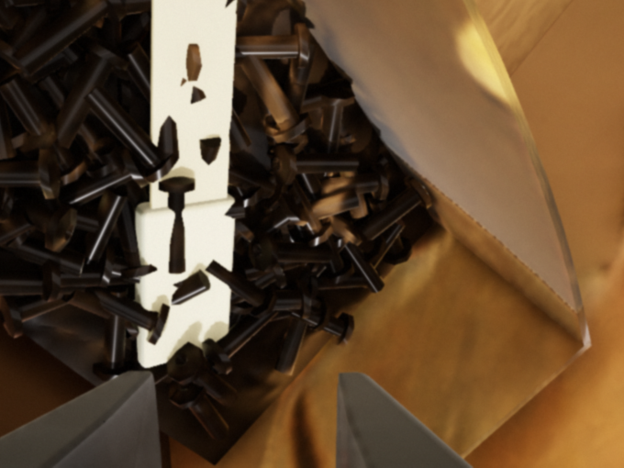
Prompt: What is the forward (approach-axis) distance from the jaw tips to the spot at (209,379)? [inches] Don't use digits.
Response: four inches

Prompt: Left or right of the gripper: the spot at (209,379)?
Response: left

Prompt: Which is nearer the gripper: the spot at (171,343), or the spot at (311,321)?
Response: the spot at (171,343)

